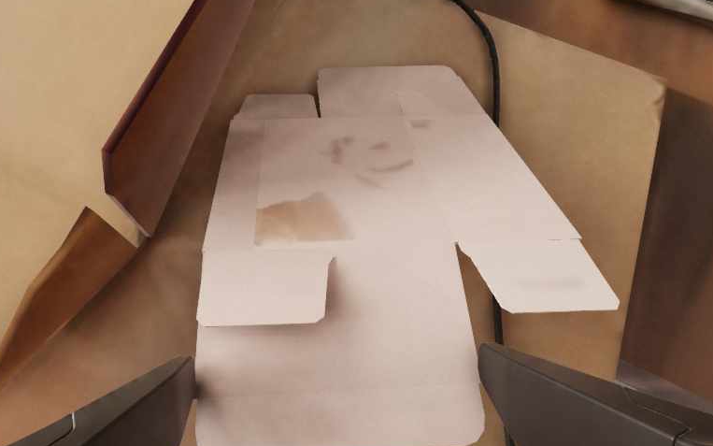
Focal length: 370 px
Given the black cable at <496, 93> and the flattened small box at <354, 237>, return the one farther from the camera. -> Of the black cable at <496, 93> and the flattened small box at <354, 237>, the more remote from the camera is the black cable.
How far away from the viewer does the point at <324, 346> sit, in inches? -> In this image, the depth of the point at <324, 346> is roughly 4.2 in.
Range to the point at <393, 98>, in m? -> The point at <393, 98> appears at a camera distance of 0.194 m.
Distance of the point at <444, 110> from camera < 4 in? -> No.
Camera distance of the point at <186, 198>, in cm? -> The point at <186, 198> has a depth from the camera of 17.6 cm.
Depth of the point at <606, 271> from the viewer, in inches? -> Along the camera's viewing axis, the point at <606, 271> is 7.7 in out.
